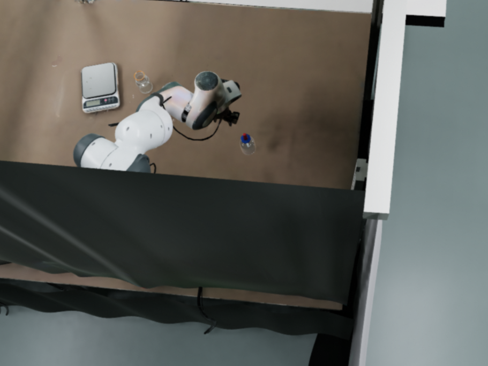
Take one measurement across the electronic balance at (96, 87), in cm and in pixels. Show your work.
Physical size ≈ 14.8 cm
Opposite edges: (81, 88), (118, 86)
Size in pixels = √((118 - 81)² + (88 - 86)²) = 37 px
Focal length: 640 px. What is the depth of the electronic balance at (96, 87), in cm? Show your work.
Distance = focal length × physical size / size in pixels = 640 × 14.8 / 37 = 256.0 cm
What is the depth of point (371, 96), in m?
3.25
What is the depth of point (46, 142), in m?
2.52
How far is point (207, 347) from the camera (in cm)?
290.4
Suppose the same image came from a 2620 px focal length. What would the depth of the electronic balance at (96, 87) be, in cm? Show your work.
Distance = focal length × physical size / size in pixels = 2620 × 14.8 / 37 = 1048.0 cm
